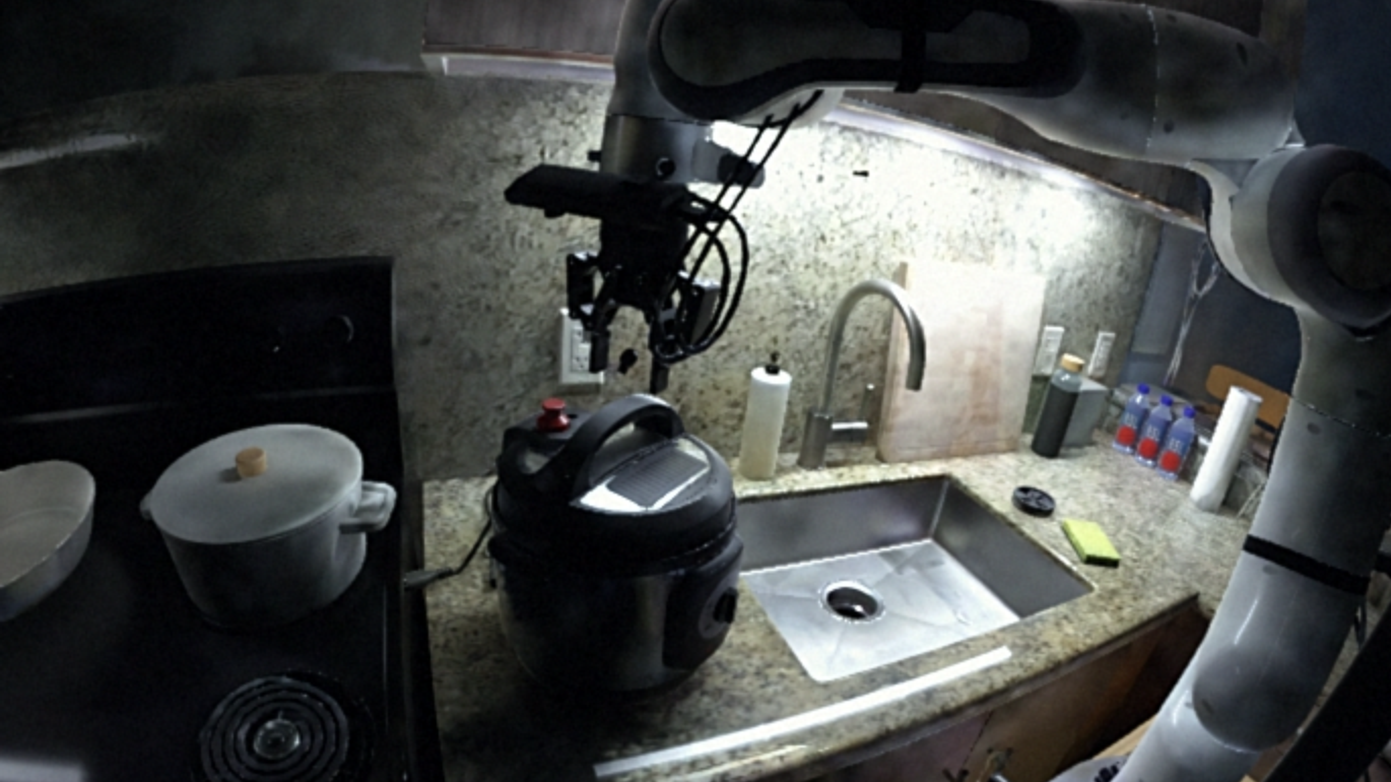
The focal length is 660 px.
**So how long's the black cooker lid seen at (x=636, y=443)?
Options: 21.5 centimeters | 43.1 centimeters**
21.5 centimeters

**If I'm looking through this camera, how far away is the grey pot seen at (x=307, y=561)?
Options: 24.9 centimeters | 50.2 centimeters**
50.2 centimeters

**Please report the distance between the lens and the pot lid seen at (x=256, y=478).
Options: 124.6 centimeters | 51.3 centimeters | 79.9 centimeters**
51.3 centimeters

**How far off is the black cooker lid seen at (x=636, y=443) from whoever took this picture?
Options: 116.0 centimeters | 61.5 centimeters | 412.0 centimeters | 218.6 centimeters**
61.5 centimeters

